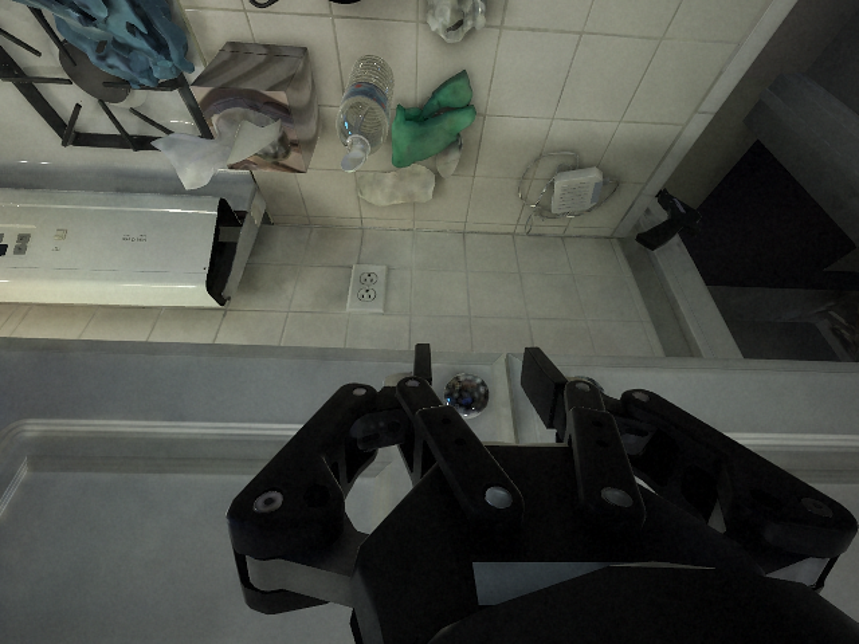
how far to strafe and how far to raise or lower to aim at the tissue near <206, 153>
Give it in centimetres. 26.8 cm to the left, then 12.6 cm up
What left-right shift would put the TCP in line with the patterned tissue box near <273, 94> (centimetres)? 19.8 cm to the left
Question for the scene: gripper goes 10 cm ahead in its facing direction — is the plastic water bottle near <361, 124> still beyond it? Return a boolean. true
What's the remaining forward stroke to the tissue near <206, 153> (centimetres)? 28.4 cm
Please tell me the depth of the patterned tissue box as seen from the camera. Give it in centimetres. 40.7 cm
Where do I need to move, side to side and up and down, to be pointing at the plastic water bottle (centimetres)? 9.2 cm to the left, then 16.0 cm up
Give the distance from the end effector fingertips to point <638, 360>. Give it in centimetres. 16.5 cm
If I want the jaws centered on the patterned tissue box vertically in the wrist view, how far up or down do I go (centimetres)? 19.5 cm up
